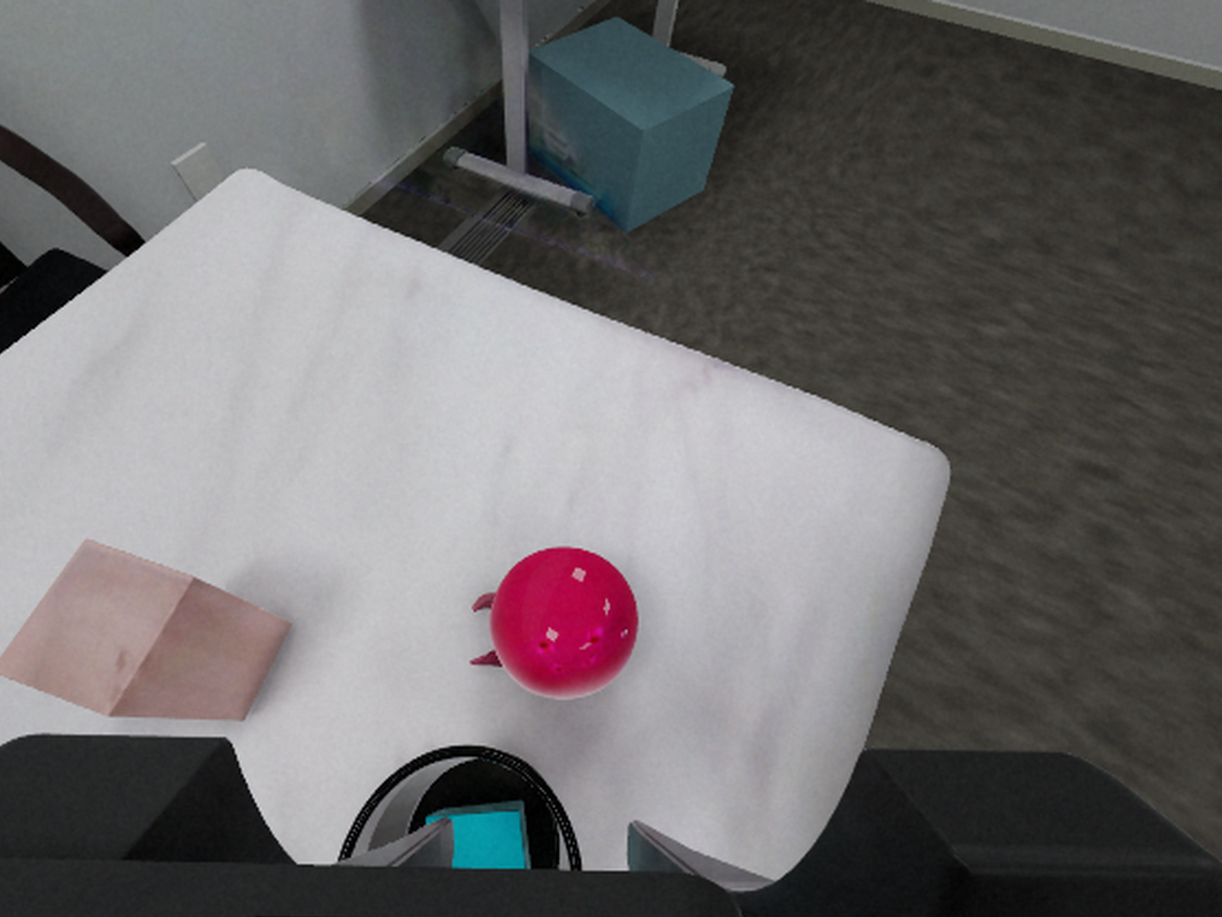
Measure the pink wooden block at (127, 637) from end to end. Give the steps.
True size: about 11.3 cm
Edges: (38, 603), (259, 688)
Apparent size = sqrt((259 - 38)^2 + (688 - 603)^2) = 237 px
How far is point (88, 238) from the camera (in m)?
1.024
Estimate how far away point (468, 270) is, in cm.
46.4
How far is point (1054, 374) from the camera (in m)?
1.306
